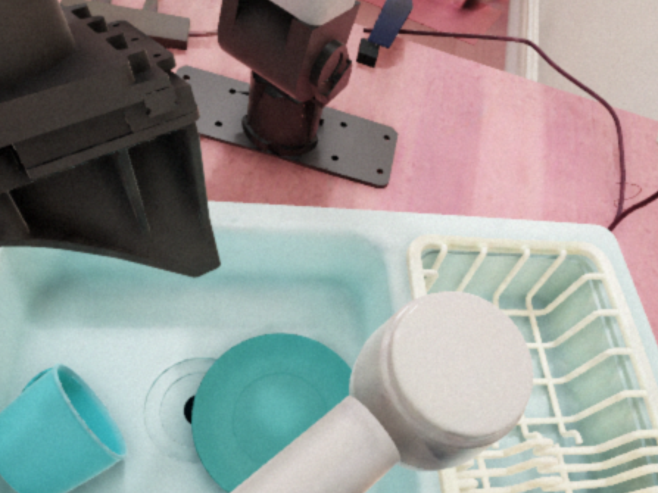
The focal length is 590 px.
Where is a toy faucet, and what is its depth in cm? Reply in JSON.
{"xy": [407, 380], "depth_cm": 12.3}
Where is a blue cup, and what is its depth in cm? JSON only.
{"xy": [59, 446], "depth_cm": 26.2}
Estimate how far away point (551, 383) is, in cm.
38.3
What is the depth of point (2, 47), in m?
0.146
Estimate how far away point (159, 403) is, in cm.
33.2
